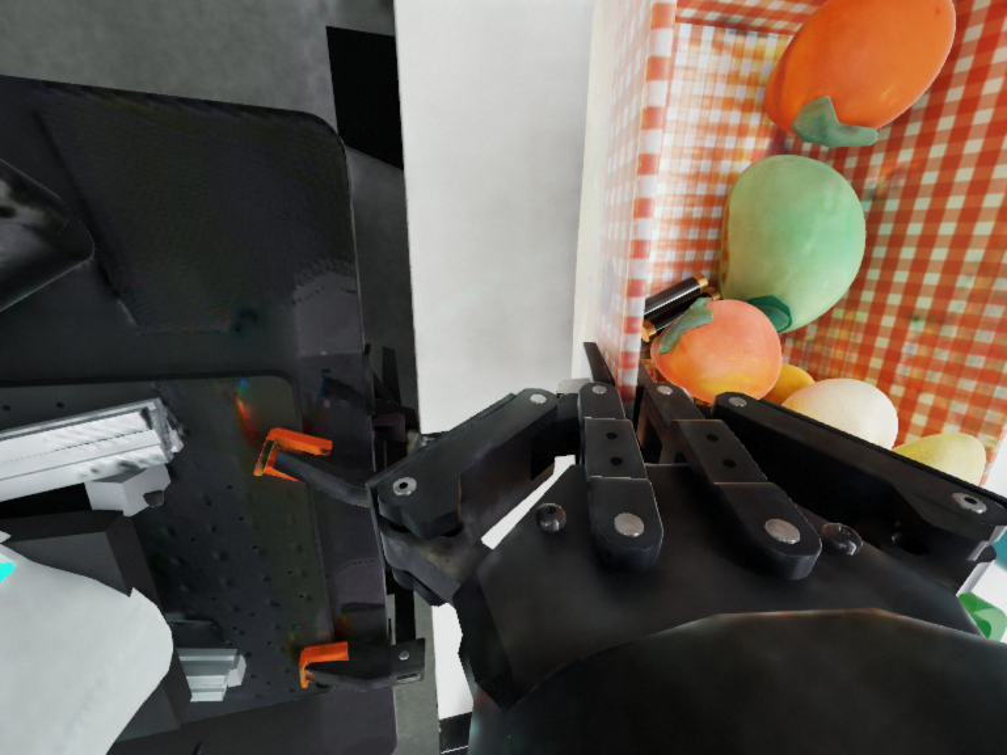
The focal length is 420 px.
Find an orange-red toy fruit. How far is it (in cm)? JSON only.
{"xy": [887, 41], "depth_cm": 14.6}
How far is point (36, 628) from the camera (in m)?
0.211
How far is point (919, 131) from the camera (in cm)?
18.9
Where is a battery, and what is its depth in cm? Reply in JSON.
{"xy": [670, 296], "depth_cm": 21.9}
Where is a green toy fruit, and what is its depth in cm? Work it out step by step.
Pixel: (791, 237)
Edges: (786, 332), (799, 156)
Size in pixels = sqrt((799 - 786)^2 + (332 - 156)^2) = 176 px
Physical size: about 7.7 cm
Distance = focal length * physical size / size in pixels = 420 * 7.7 / 176 = 18.4 cm
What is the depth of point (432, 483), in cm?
9.0
